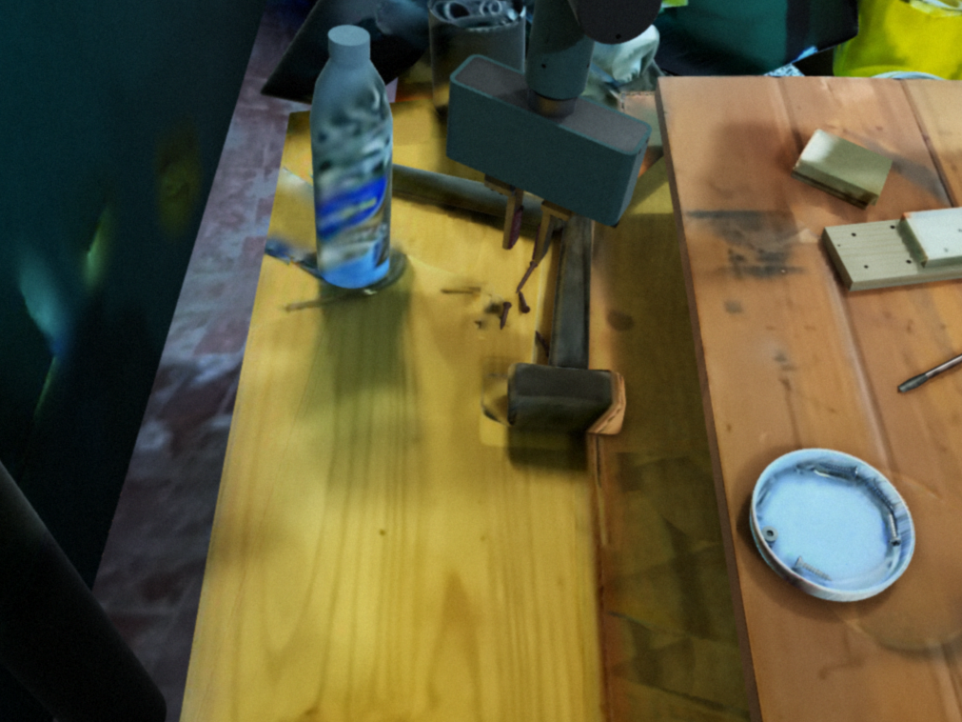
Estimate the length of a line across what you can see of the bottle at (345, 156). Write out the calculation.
Real size ≈ 6.3 cm
Opposite edges: (312, 156), (392, 156)
Size in pixels = 392 - 312 = 80 px
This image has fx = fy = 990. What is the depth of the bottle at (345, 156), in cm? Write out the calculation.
Distance from the camera = focal length · real size / size in pixels = 990 · 6.3 / 80 = 78.0 cm
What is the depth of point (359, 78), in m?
0.74
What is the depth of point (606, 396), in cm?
77.5
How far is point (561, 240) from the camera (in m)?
0.91
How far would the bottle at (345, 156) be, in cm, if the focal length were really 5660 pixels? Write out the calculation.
Distance from the camera = focal length · real size / size in pixels = 5660 · 6.3 / 80 = 445.7 cm
